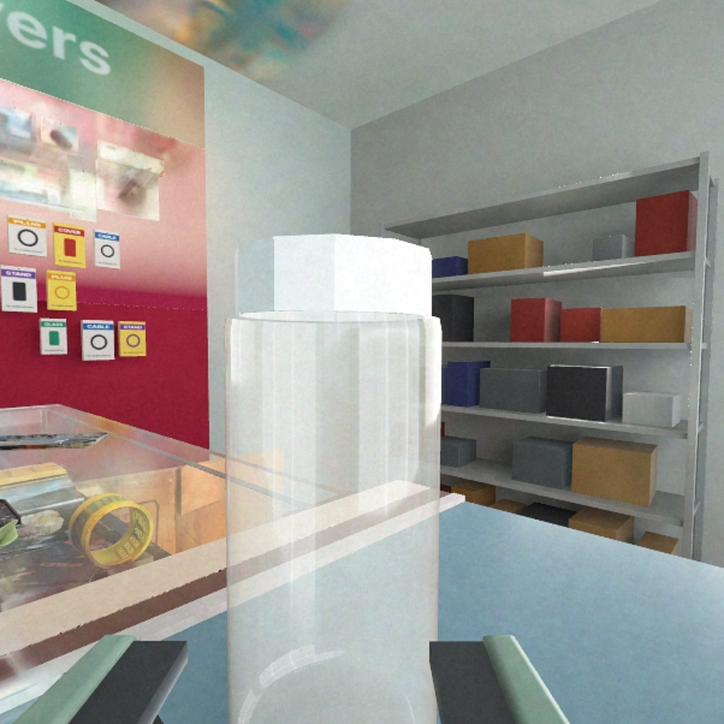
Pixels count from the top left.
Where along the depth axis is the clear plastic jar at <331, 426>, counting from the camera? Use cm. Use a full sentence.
The clear plastic jar at <331, 426> lies at roughly 11.3 centimetres from the camera.
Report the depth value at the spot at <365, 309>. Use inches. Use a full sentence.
The depth of the spot at <365, 309> is 4.6 inches.
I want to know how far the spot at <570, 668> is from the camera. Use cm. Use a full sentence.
From the lens, the spot at <570, 668> is about 18.1 centimetres away.
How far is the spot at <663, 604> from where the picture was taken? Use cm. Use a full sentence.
In this image, the depth of the spot at <663, 604> is roughly 22.5 centimetres.
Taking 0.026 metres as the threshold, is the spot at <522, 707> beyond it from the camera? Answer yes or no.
yes
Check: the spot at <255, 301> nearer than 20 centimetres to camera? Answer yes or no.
yes
